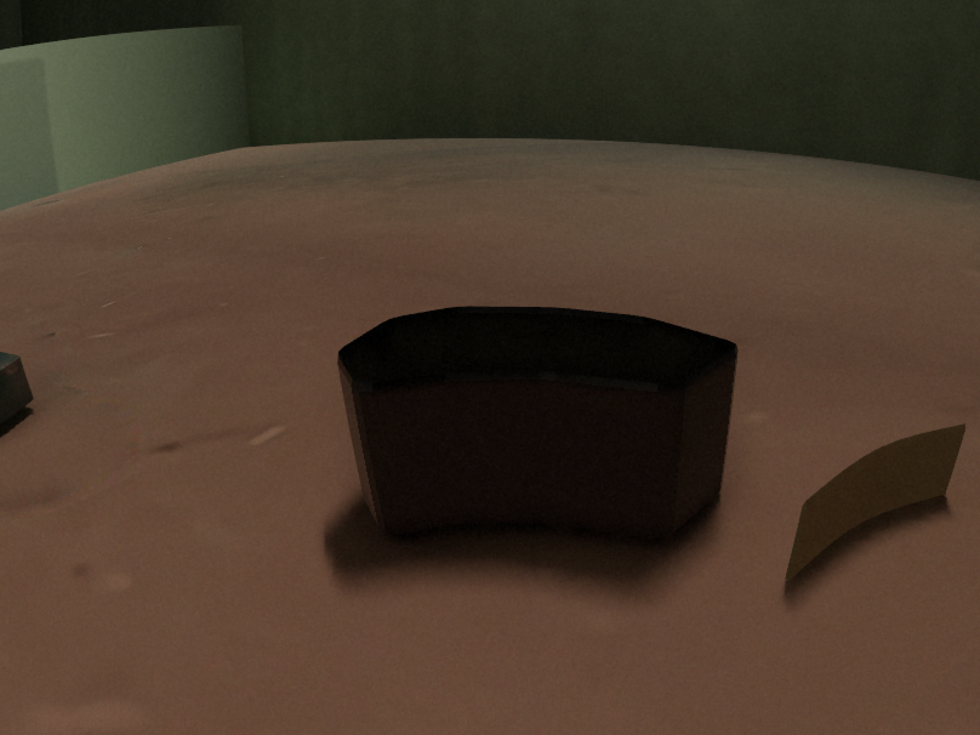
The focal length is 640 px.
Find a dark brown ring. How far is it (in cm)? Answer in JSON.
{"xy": [445, 402], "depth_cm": 8.0}
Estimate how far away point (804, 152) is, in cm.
80.8
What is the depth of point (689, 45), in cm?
81.8
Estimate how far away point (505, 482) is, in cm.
8.6
